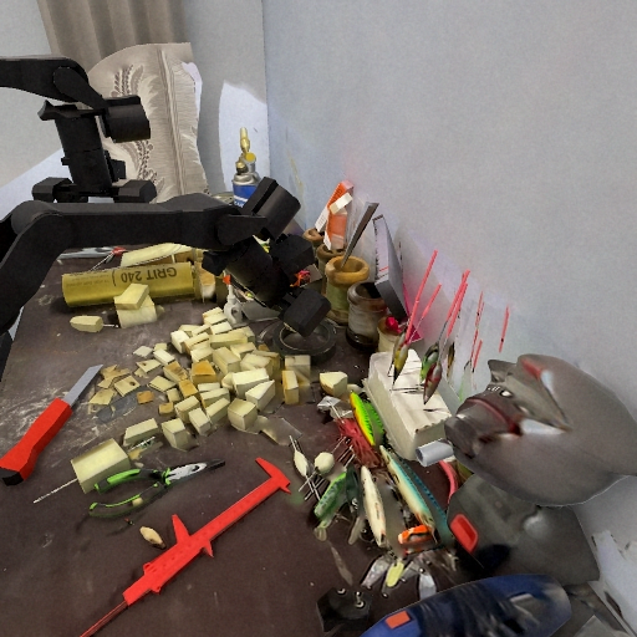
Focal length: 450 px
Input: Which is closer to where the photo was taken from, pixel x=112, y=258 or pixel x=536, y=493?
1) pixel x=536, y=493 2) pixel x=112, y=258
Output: 1
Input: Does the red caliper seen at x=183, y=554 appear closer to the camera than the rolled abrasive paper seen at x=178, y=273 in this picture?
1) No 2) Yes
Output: 2
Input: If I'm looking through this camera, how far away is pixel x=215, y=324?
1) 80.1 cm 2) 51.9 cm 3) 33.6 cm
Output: 1
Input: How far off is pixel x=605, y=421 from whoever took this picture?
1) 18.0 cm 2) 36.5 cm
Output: 2
